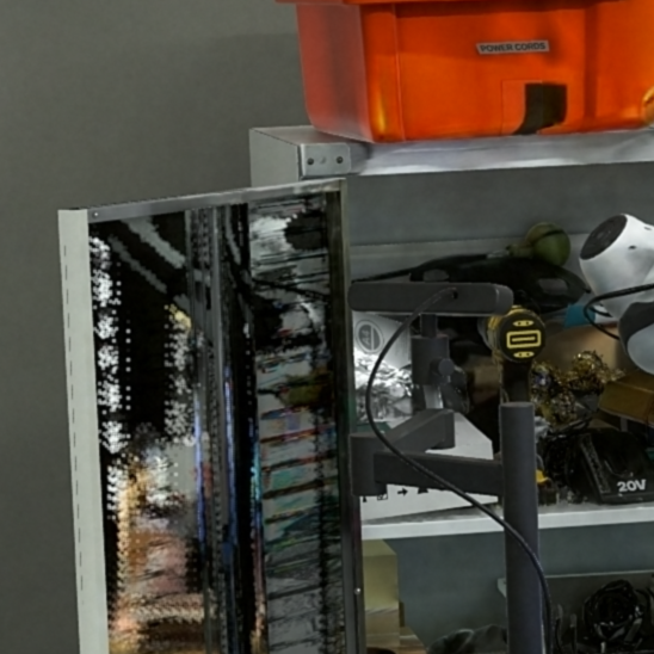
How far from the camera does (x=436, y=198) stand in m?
4.23

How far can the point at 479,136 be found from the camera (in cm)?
373.8

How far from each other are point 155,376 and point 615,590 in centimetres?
86.7

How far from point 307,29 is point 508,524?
1.02m

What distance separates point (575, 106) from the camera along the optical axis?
373.4cm

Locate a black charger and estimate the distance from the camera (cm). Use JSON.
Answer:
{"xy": [621, 454], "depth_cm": 398.7}

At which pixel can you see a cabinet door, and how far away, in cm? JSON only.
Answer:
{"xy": [189, 648], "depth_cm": 363.4}

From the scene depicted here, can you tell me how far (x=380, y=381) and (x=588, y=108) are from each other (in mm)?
500

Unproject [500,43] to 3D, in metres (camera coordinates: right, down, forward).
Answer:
(0.186, -0.304, 3.708)

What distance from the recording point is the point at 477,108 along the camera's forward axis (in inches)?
146.25

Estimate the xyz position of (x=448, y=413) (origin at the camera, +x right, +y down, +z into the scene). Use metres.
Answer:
(0.118, 0.084, 3.373)

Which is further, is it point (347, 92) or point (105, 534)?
point (347, 92)

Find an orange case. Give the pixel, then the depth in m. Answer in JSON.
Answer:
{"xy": [382, 68], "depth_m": 3.678}

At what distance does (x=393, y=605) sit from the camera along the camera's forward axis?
13.335ft

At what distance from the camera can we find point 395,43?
3683 mm

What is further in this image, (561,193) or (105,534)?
(561,193)

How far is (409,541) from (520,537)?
117.7 cm

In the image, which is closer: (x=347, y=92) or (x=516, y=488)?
(x=516, y=488)

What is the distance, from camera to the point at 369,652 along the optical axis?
4027 mm

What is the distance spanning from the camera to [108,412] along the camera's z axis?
3.52 meters
